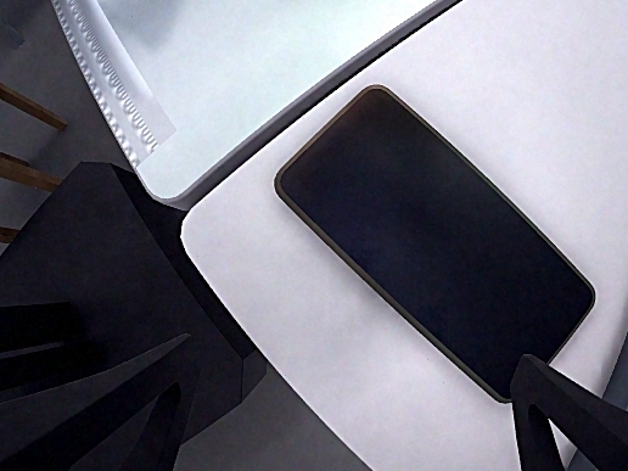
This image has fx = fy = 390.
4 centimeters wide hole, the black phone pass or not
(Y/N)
N
